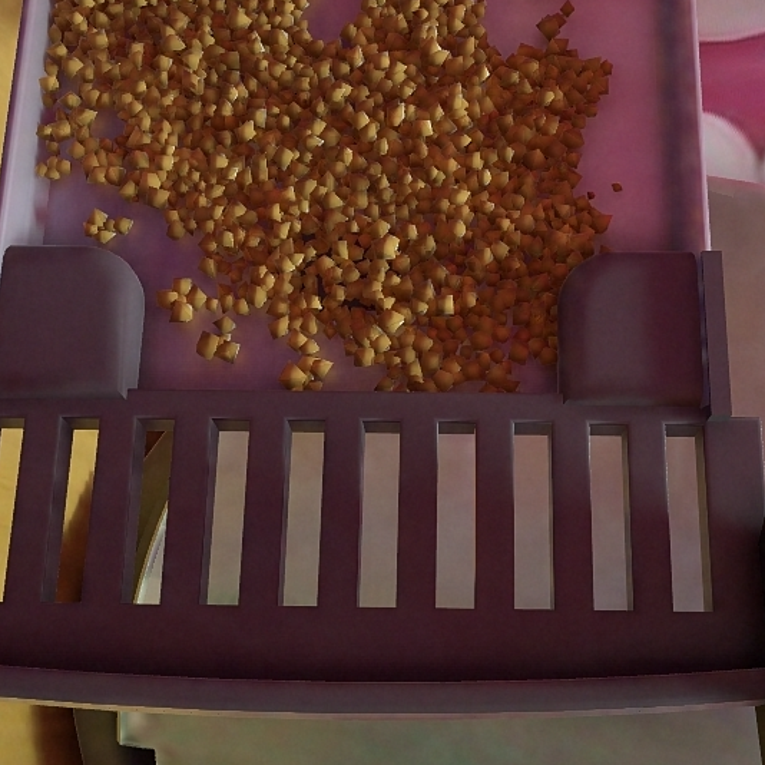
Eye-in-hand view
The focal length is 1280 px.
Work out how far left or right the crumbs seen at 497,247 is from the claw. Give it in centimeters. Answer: right: 1.3 cm
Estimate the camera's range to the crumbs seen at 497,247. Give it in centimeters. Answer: 10.8 cm
